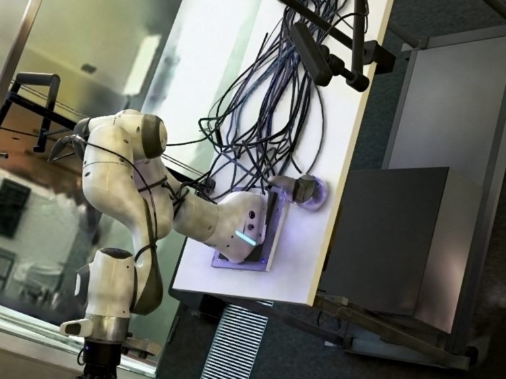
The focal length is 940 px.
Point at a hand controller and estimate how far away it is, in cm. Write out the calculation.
Location: (296, 189)
Edge pixels: (273, 175), (325, 199)
Size in pixels = √((325 − 273)² + (199 − 175)²) = 57 px
True size ≈ 15.3 cm
Depth = focal length × true size / size in pixels = 940 × 15.3 / 57 = 252.3 cm
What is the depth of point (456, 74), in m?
3.30
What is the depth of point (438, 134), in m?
3.26
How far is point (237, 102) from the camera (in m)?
2.99
